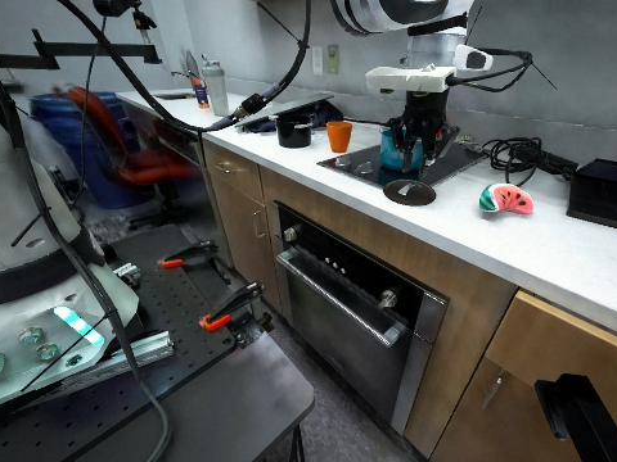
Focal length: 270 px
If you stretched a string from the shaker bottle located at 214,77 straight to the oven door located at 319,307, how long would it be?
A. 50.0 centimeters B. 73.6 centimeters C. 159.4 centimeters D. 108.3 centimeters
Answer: D
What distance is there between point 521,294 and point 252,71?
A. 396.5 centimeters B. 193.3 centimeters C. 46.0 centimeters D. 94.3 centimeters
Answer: B
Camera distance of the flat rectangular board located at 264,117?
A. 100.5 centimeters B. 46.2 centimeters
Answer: A
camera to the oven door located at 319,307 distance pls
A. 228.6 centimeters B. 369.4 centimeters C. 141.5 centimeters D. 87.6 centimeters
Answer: D
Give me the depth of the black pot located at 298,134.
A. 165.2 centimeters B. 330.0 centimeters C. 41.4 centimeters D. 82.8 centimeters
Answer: D
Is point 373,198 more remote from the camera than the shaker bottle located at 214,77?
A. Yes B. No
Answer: B
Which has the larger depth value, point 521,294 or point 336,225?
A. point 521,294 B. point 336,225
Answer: B
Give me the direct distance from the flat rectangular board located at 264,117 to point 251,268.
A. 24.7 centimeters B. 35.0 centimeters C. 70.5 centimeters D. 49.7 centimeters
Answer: C
